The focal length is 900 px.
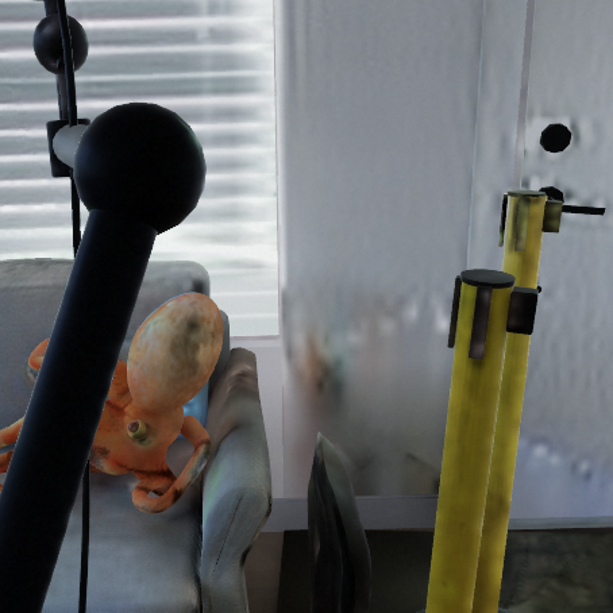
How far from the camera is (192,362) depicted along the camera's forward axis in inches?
61.45

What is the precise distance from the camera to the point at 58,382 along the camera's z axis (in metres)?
0.295

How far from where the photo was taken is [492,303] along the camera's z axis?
1.143 meters

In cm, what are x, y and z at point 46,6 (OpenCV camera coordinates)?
(-15.3, -17.6, 52.2)

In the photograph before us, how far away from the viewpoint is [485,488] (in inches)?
48.59

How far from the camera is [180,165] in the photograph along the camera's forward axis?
12.02 inches

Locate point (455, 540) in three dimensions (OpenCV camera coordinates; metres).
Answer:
(0.200, 0.319, 1.246)

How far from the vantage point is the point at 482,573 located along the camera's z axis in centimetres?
179.4

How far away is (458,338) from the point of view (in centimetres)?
118.1

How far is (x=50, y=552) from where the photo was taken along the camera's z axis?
0.291 m

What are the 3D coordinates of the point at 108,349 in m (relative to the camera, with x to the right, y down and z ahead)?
(-0.067, 0.015, 0.302)

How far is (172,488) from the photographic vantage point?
1.650 meters
